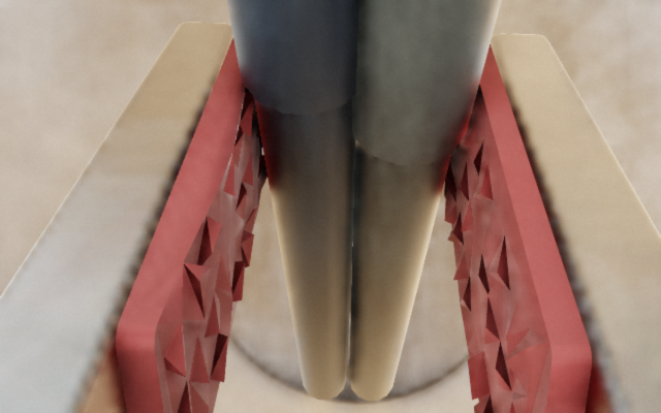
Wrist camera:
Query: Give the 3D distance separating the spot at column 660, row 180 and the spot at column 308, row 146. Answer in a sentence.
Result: The distance from the spot at column 660, row 180 to the spot at column 308, row 146 is 4.0 centimetres.
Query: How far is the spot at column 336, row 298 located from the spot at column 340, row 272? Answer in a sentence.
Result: The Euclidean distance from the spot at column 336, row 298 to the spot at column 340, row 272 measures 0.8 centimetres.
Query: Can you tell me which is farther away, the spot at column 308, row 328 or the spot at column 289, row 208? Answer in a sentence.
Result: Between the spot at column 308, row 328 and the spot at column 289, row 208, the one lying at greater depth is the spot at column 308, row 328.
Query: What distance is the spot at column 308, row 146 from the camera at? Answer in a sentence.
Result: From the viewpoint of this photo, the spot at column 308, row 146 is 6.3 centimetres away.
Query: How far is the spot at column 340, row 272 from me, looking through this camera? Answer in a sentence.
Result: The distance between the camera and the spot at column 340, row 272 comes out to 8.9 centimetres.
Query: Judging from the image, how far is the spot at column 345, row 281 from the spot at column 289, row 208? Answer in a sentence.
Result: As the crow flies, the spot at column 345, row 281 to the spot at column 289, row 208 is 2.3 centimetres.
